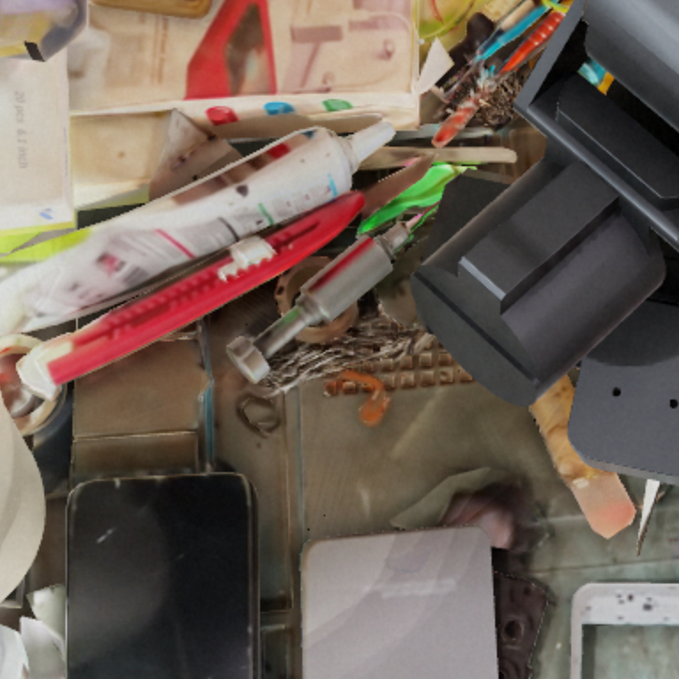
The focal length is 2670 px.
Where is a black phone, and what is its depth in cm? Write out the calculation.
Position in the image: (158, 602)
Edges: (65, 602), (259, 602)
Size in the image = 259 - 65 = 194 px
Actual size ≈ 7.3 cm
Depth = focal length * actual size / size in the image = 2670 * 7.3 / 194 = 100.5 cm
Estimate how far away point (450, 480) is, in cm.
103.2
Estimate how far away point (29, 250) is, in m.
1.067
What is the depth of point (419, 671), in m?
0.997
